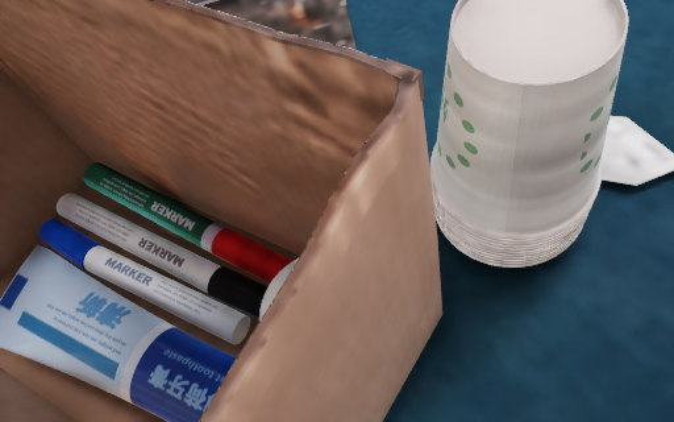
- Distance (the spot at (x=629, y=330), the white marker seen at (x=152, y=289)): 0.219 metres
- farther one between the white marker seen at (x=152, y=289) and the spot at (x=395, y=144): The white marker seen at (x=152, y=289)
- the spot at (x=491, y=342) vs the spot at (x=113, y=203) farther: The spot at (x=113, y=203)
